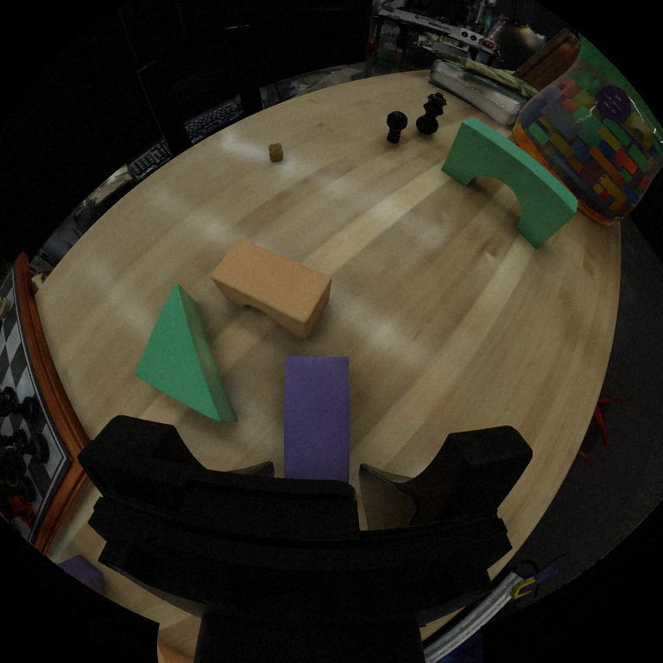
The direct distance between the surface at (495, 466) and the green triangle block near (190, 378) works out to 16.1 centimetres.
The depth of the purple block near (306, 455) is 13.9 centimetres.
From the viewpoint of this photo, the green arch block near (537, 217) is 21.3 centimetres away.
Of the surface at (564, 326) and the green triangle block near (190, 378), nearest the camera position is the green triangle block near (190, 378).
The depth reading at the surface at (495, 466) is 4.4 centimetres.
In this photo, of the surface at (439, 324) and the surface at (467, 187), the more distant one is the surface at (467, 187).
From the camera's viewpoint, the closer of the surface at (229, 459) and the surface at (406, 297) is the surface at (229, 459).
